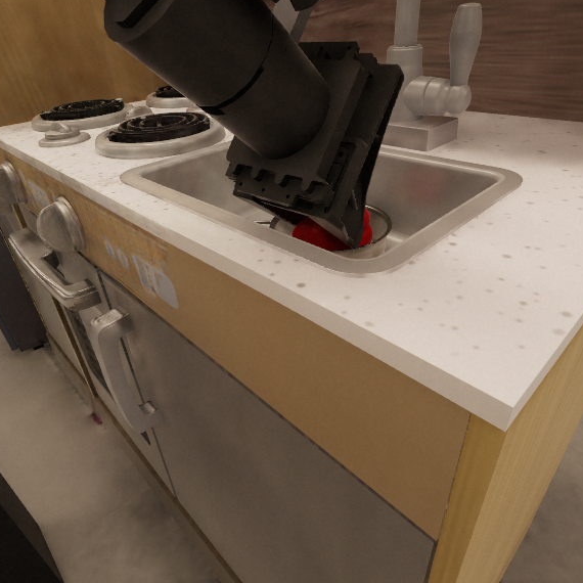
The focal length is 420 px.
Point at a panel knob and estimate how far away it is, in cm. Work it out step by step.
Position in the image: (58, 218)
Edges: (46, 207), (68, 252)
Apparent size = sqrt((68 - 46)**2 + (252 - 207)**2) = 50 px
Real size ~ 4.7 cm
Depth = focal length * real size / apparent size = 420 * 4.7 / 50 = 39.5 cm
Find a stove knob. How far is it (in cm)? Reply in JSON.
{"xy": [58, 130], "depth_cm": 45.9}
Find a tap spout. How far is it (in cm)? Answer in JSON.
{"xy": [404, 17], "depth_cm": 33.7}
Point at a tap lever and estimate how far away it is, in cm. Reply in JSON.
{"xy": [461, 69], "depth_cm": 32.4}
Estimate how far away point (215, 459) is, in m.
0.399
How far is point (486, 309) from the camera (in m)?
0.168
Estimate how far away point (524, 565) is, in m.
0.636
